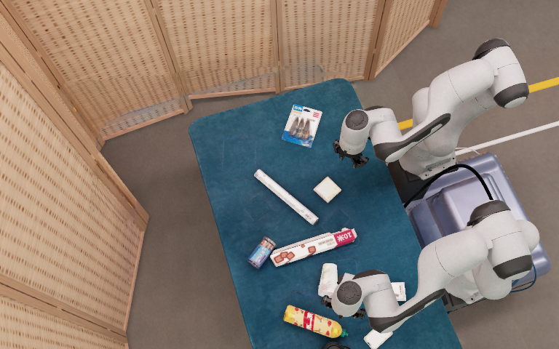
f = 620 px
1. Check whether the distance from the camera to the white roll at [262, 176] is below 1 m.
no
2. Check whether the distance from the camera to the long white box at [281, 257] is below 5 m.
yes
3. Check whether the distance from the camera to pixel [199, 121] is below 5.4 m.
yes
4. Check whether the distance from the camera to the yellow bottle at [304, 318] is below 1 m.
no
5. Check whether the distance from the camera to pixel [97, 233] is below 1 m.
no
6. Check whether the distance from the camera to pixel [450, 222] is below 3.5 m.
yes
7. how far away is the white roll at [262, 176] from the yellow bottle at [304, 318]
0.58 m
